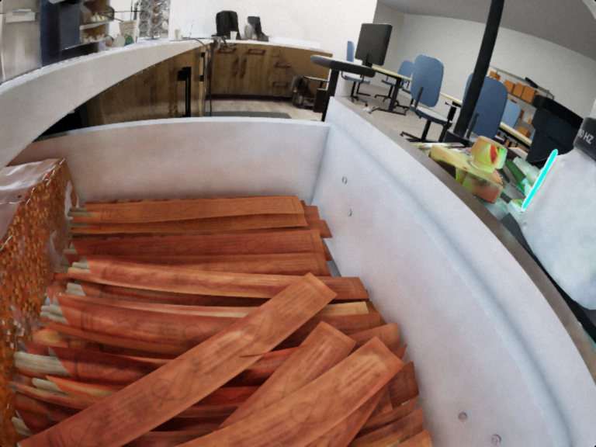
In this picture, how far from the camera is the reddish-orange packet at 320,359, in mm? 121 mm.
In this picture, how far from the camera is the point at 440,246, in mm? 119 mm.
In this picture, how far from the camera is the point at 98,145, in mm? 171 mm.
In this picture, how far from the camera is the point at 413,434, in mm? 102 mm.
